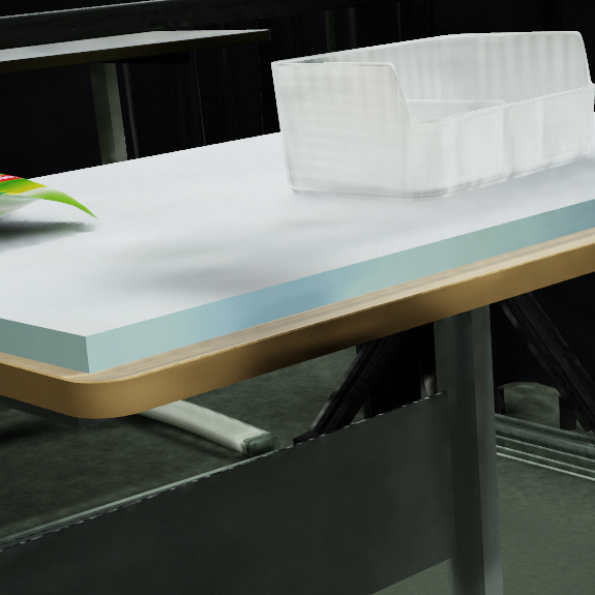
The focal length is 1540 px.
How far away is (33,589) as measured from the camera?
1.25 meters

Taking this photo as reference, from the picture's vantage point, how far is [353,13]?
254.0 centimetres

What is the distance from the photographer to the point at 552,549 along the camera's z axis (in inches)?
82.36

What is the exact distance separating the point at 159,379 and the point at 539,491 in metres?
1.66

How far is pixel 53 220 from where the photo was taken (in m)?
1.07

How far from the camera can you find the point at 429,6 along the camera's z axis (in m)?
2.46

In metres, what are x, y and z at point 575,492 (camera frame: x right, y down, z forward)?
(0.415, 0.290, 2.300)

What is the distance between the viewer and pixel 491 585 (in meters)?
1.60

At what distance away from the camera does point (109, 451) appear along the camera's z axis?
8.724ft

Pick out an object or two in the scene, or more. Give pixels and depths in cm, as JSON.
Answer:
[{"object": "clear plastic divided box", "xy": [362, 157], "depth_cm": 104.1}]

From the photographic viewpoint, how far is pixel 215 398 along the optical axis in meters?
2.93

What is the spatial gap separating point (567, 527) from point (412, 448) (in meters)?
0.70

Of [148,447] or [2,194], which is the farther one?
[148,447]

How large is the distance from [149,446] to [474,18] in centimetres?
93.7

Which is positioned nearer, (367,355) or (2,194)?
(2,194)

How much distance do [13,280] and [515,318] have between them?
162.5cm

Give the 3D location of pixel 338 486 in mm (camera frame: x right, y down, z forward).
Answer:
(40, 182, 1481)

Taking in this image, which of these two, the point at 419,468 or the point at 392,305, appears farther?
the point at 419,468
